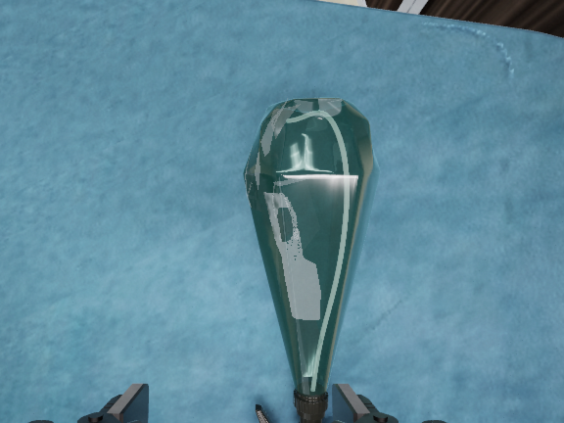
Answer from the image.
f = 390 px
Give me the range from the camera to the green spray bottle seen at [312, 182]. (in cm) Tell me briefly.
The depth is 26.8 cm.
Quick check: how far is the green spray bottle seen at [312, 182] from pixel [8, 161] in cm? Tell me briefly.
About 29.5 cm, straight-line.
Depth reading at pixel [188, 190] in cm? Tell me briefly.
Maybe 35.8 cm.
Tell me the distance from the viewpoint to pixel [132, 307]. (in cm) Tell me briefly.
About 34.8 cm from the camera.
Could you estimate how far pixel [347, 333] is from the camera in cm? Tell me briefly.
35.8 cm from the camera.
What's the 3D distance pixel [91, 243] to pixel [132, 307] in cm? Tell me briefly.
Somewhere around 7.2 cm.
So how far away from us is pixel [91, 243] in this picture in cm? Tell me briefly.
Pixel [91, 243] sits about 35.0 cm away.
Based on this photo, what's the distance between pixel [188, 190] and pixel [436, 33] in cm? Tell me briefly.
That's roughly 27.7 cm.
